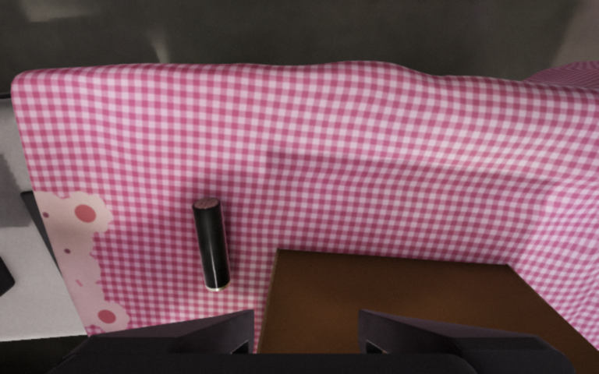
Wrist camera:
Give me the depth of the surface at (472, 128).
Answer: Roughly 21.0 cm
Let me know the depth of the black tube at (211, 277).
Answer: Roughly 24.3 cm
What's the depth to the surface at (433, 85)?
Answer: Roughly 20.8 cm
